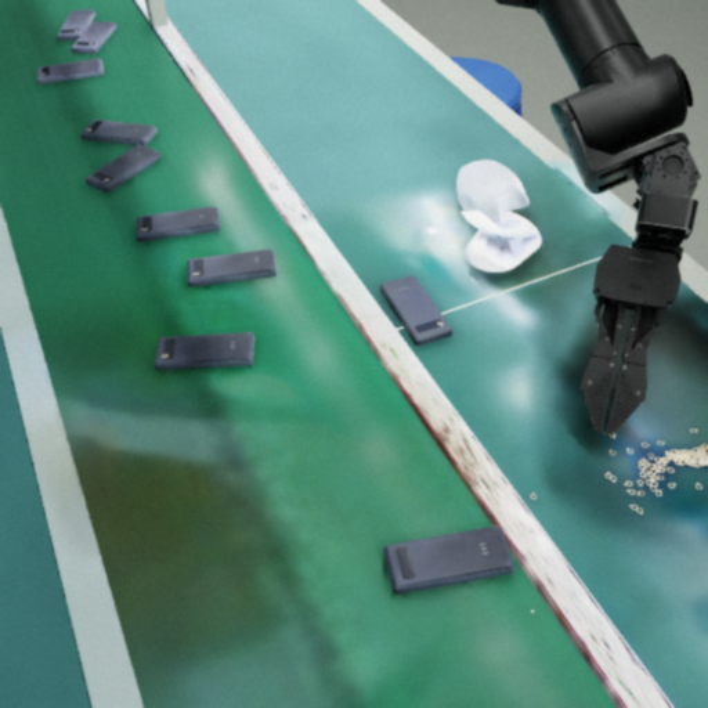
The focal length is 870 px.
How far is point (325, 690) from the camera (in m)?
0.73
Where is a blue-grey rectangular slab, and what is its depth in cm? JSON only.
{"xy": [80, 25], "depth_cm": 167.0}
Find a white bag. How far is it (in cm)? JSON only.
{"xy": [486, 250], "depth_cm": 106.1}
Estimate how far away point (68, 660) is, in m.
0.76
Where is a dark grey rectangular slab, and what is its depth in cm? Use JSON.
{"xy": [407, 296], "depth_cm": 106.4}
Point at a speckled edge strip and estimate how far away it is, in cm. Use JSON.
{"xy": [432, 405], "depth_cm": 94.8}
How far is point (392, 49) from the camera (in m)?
1.56
